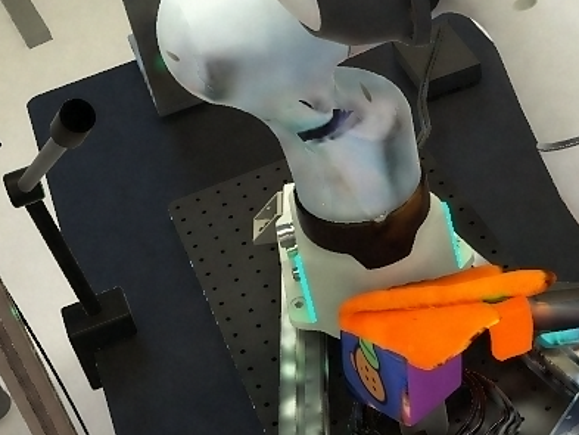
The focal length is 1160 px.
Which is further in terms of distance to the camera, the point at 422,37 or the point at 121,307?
the point at 121,307

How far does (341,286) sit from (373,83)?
0.193 meters

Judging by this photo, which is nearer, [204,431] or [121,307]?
[204,431]

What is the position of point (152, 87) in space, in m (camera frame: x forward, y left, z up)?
(1.467, 0.174, 0.165)

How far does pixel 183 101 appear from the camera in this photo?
4.943 ft

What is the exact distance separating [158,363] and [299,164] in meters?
0.337

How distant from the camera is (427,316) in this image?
0.966 m

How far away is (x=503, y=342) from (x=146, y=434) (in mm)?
358

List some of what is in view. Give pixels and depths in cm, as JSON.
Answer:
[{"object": "orange cloth", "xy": [511, 329], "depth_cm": 101.0}]

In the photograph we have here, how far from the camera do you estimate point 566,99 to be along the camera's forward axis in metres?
0.471

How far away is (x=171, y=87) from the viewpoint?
1.479m

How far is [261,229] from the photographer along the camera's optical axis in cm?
129.3

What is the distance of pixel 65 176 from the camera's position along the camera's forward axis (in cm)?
146.5

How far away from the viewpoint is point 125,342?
4.014 ft

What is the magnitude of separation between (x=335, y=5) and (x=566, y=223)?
756mm

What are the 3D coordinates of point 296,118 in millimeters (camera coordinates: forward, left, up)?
(896, -6, 76)

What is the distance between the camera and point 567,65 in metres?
0.465

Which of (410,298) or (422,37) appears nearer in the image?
(422,37)
